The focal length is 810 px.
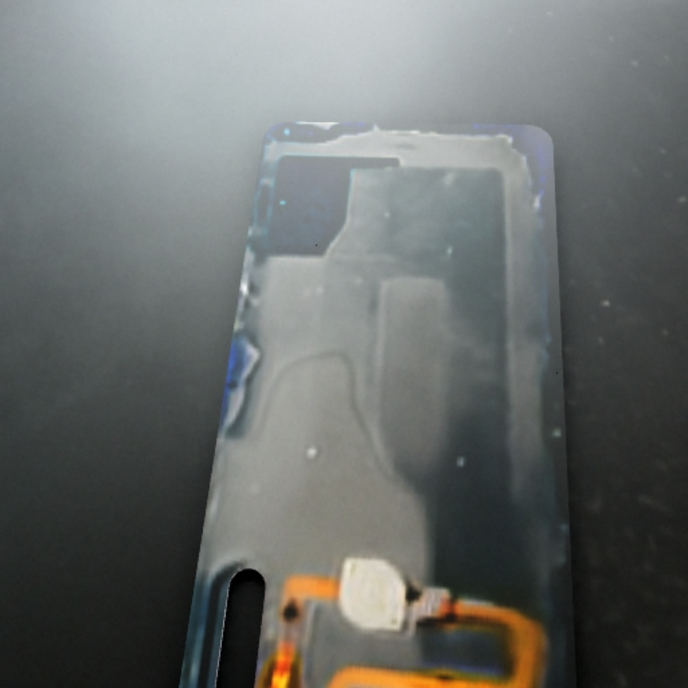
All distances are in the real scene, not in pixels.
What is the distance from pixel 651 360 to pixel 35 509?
0.131m

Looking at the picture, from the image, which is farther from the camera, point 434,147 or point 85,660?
point 434,147

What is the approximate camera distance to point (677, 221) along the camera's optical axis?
7.38 inches

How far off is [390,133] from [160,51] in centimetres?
7.1

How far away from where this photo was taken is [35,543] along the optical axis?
0.161 meters

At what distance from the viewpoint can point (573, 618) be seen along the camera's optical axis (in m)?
0.146

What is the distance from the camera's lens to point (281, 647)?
14.7cm

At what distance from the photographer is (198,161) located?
204 millimetres

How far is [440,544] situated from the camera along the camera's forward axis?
15.4 cm

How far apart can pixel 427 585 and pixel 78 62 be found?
16.7 centimetres

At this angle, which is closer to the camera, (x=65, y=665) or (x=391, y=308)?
(x=65, y=665)

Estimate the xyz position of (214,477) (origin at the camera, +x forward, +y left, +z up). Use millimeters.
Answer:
(162, 26, -27)

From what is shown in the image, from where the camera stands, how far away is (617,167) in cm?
19.6

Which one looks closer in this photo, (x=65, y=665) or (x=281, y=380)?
(x=65, y=665)

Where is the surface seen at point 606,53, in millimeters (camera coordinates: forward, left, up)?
(213, -69, 76)

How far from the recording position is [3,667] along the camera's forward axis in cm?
15.0

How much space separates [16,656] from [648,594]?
11.8 centimetres

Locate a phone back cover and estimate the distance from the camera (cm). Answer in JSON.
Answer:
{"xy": [350, 370], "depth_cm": 17.3}
